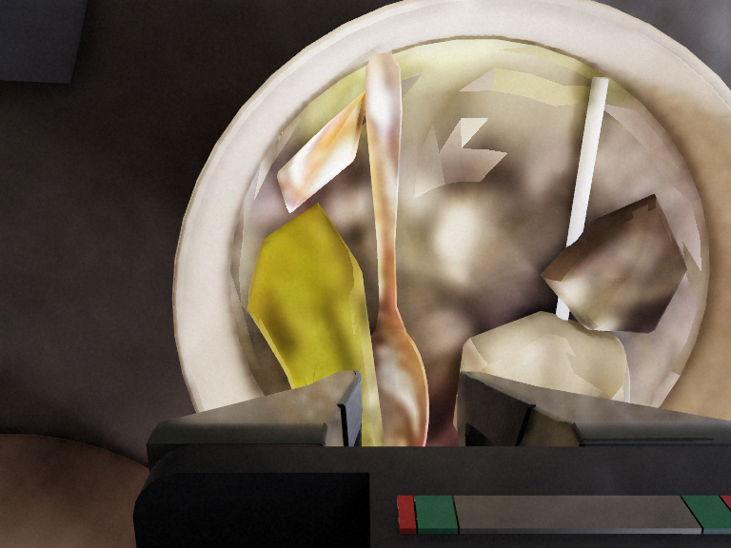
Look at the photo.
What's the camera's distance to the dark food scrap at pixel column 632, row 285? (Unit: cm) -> 26.3 centimetres
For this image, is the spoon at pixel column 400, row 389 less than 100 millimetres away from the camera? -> nope
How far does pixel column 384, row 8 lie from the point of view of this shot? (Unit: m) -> 0.214 metres
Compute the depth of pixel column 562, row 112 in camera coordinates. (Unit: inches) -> 10.2 inches
